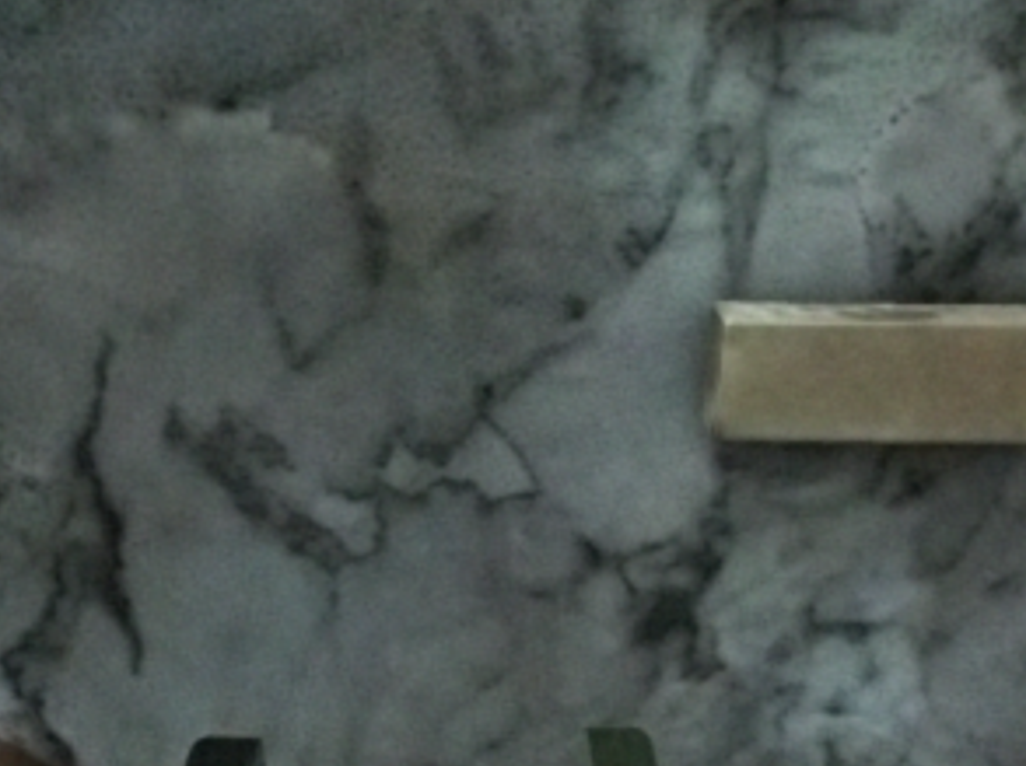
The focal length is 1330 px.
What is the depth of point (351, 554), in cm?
29.2
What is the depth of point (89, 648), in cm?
30.2
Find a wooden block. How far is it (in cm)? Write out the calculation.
Position in the image: (810, 396)
Opposite edges: (909, 444), (910, 305)
Size in the image = √((910 - 909)² + (444 - 305)²) = 139 px
Physical size ≈ 2.7 cm
Depth = focal length · physical size / size in the image = 1330 · 2.7 / 139 = 25.8 cm
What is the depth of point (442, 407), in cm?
27.8
